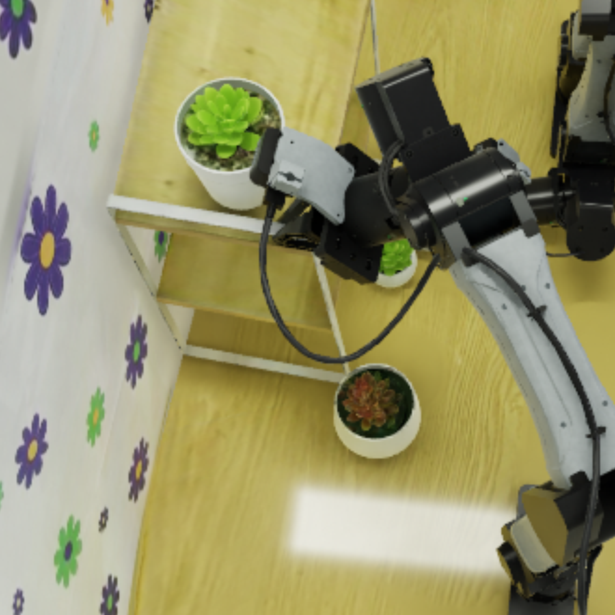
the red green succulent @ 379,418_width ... 0.10 m
